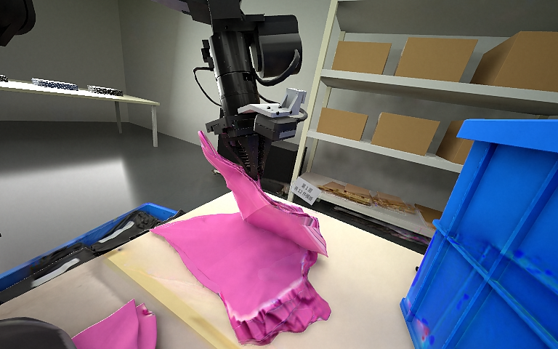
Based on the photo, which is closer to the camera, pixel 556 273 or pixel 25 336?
pixel 556 273

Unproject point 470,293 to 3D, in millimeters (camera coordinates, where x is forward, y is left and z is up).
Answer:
(199, -207, -129)

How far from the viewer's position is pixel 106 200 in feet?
5.309

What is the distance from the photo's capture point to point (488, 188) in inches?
8.06

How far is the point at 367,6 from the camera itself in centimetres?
151.0

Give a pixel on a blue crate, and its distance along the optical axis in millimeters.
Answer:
(22, 269), 610 millimeters

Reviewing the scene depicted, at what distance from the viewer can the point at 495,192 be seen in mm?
196

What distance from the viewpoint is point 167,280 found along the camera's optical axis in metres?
0.288

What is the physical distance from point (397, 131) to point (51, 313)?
1975 mm

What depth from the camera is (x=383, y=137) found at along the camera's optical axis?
165.7 centimetres

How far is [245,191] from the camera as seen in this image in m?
0.340

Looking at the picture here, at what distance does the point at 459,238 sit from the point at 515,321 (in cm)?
9.1

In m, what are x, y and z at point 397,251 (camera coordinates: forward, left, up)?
(0.467, -0.301, -0.194)

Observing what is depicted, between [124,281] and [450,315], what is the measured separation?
43.7cm

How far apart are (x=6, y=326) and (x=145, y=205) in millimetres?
986

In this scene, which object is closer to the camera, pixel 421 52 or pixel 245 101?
pixel 245 101

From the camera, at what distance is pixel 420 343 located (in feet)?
0.841

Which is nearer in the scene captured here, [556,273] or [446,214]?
[556,273]
